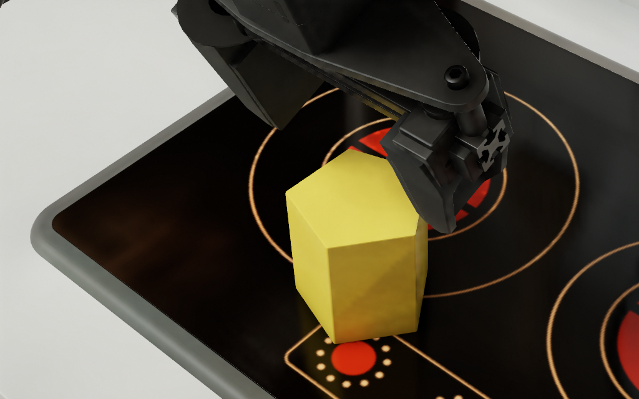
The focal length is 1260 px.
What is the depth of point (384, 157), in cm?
42.3
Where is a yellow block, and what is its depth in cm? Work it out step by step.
Pixel: (347, 259)
Edge pixels: (349, 149), (370, 338)
Apparent size = sqrt((370 - 349)^2 + (338 - 149)^2) = 190 px
Physical size ≈ 5.5 cm
Depth = focal length * physical size / apparent size = 1260 * 5.5 / 190 = 36.5 cm
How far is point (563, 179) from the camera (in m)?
0.410
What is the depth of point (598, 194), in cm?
40.4
